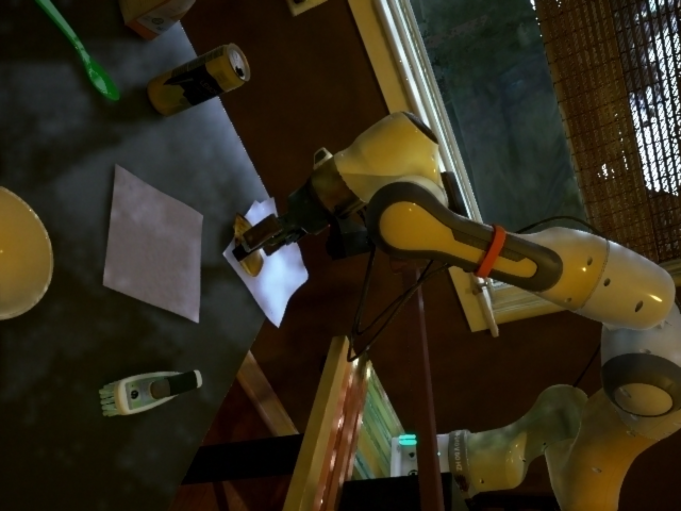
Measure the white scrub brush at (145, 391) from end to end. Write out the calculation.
Physical span ≈ 10.7 cm
Endpoints: (101, 401), (201, 379)
Span in pixels = √((201 − 101)² + (401 − 379)²) = 102 px
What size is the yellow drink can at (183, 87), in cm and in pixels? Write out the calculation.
Physical span ≈ 15.0 cm
Endpoints: (149, 103), (245, 59)
Span in pixels = √((245 − 149)² + (103 − 59)²) = 106 px
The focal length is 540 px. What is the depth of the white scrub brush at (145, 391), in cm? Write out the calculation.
Distance from the camera = focal length × physical span ÷ span in pixels = 540 × 10.7 ÷ 102 = 56.6 cm
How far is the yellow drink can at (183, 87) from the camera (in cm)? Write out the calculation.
Distance from the camera = focal length × physical span ÷ span in pixels = 540 × 15.0 ÷ 106 = 76.4 cm
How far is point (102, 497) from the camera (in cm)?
53.7
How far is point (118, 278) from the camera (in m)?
0.628
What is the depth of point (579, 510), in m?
0.927
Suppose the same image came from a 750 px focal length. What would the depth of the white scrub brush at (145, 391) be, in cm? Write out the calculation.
Distance from the camera = focal length × physical span ÷ span in pixels = 750 × 10.7 ÷ 102 = 78.7 cm
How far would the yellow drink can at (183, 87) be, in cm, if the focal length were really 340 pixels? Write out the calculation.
Distance from the camera = focal length × physical span ÷ span in pixels = 340 × 15.0 ÷ 106 = 48.1 cm
